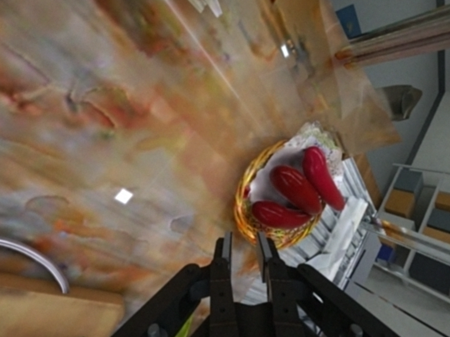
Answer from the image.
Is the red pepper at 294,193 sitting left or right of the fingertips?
Pretty sure it's right.
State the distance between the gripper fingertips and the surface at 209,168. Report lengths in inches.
4.3 in away.
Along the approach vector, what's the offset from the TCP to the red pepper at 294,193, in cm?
Estimated 10.4 cm.
